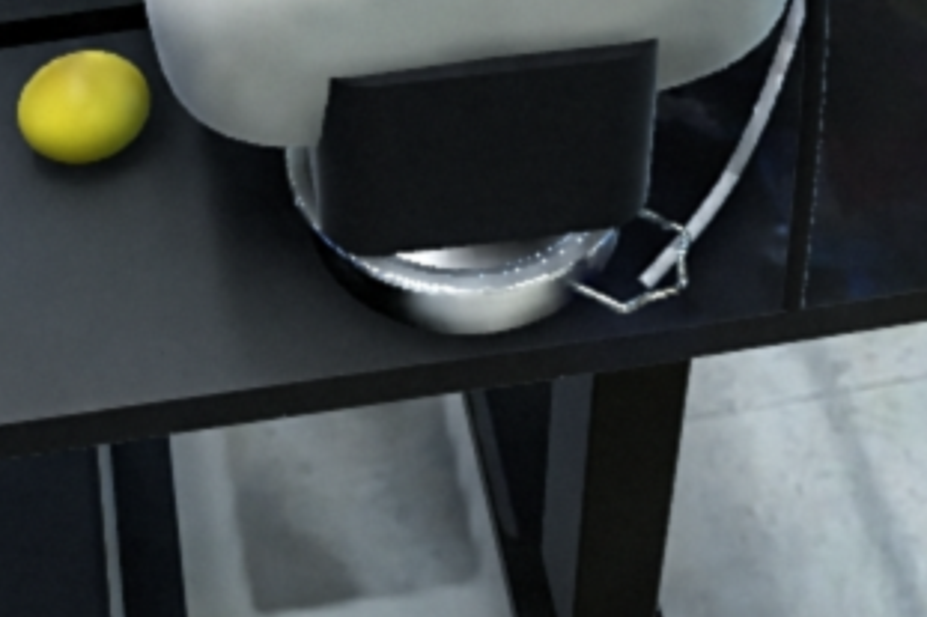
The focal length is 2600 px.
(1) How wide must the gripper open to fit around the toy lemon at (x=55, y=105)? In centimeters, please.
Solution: 3.6 cm
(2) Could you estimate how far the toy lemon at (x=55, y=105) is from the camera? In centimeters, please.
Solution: 72.8 cm
